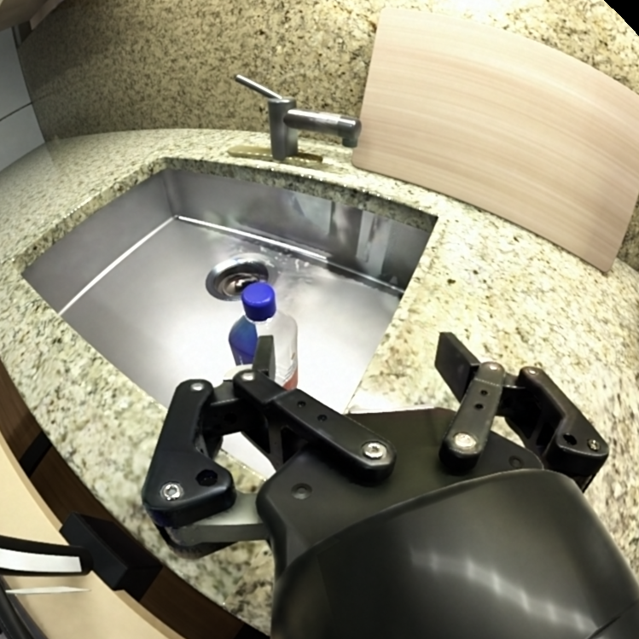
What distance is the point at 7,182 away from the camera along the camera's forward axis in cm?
66.2

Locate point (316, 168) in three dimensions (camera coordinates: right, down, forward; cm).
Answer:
(-0.2, -24.6, 47.5)

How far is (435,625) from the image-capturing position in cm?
2.1

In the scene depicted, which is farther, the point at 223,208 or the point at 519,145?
the point at 223,208

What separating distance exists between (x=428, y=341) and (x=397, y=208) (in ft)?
0.786

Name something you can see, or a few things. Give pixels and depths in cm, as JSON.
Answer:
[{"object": "cutting board", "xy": [474, 101], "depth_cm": 34.7}]

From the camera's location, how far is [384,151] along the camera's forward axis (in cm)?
44.3

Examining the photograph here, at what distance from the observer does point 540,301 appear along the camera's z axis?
0.300 m

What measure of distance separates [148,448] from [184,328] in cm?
31.0

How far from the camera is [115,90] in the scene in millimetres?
657

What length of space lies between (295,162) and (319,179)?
0.064m

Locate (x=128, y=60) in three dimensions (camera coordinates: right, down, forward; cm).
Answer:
(-51.5, -75.1, 56.3)

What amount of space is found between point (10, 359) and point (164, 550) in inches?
10.72

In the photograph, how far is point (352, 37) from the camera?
0.390 meters

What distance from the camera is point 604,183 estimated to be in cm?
30.2

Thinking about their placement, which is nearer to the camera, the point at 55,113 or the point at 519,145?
the point at 519,145

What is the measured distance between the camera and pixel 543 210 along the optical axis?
0.370m
